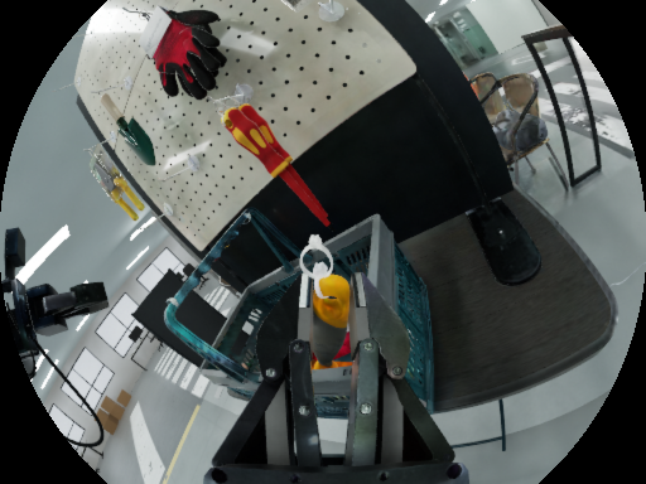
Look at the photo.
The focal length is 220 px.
Work out how far left or right the blue grey basket near x=273, y=282 is from the claw. Measure in m.
Probably 0.093 metres to the left.
To grab the green trowel near x=135, y=138, do I steer left or right?
Pretty sure it's left.
what's the forward distance to the green trowel near x=135, y=138 from the fingertips along the gripper's axis
Measure in m.
0.233 metres in the pointing direction.
How far in front of the end effector tip, along its axis, is the blue grey basket near x=273, y=282 in m?
It's 0.169 metres.
